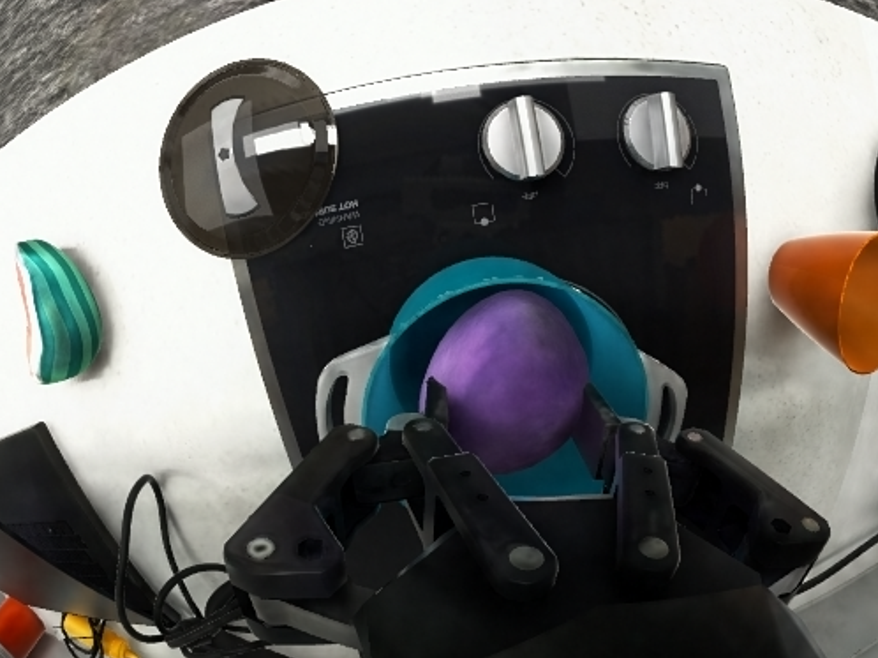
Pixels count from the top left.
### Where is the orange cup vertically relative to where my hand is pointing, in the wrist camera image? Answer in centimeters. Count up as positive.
+4.4

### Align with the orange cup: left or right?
right

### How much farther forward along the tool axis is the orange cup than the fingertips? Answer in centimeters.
4.0

